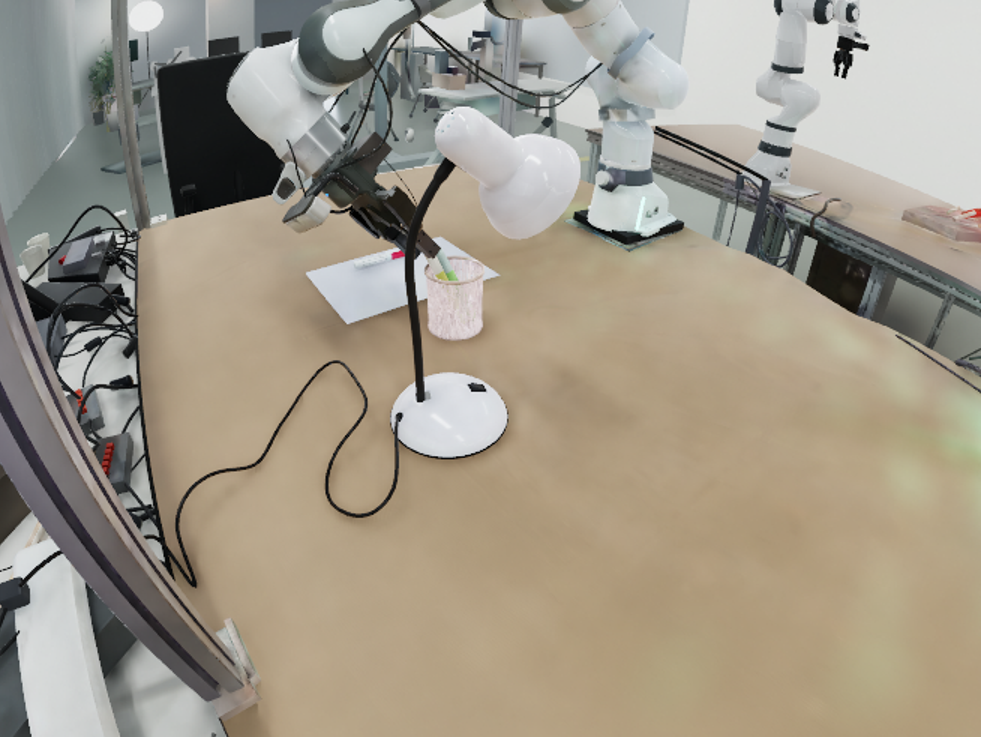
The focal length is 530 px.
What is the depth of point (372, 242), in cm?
103.6
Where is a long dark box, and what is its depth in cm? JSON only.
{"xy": [3, 497], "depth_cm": 32.6}
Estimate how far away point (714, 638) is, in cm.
40.2
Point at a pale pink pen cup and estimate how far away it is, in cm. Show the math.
Pixel: (438, 314)
Edges: (454, 255), (454, 340)
Apparent size = 340 − 255 = 85 px
Actual size ≈ 13.0 cm
Distance = focal length × actual size ÷ apparent size = 530 × 13.0 ÷ 85 = 81.1 cm
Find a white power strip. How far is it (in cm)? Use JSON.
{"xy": [63, 638], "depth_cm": 22.1}
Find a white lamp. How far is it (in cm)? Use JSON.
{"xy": [468, 421], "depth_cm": 58.0}
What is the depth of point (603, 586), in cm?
44.7
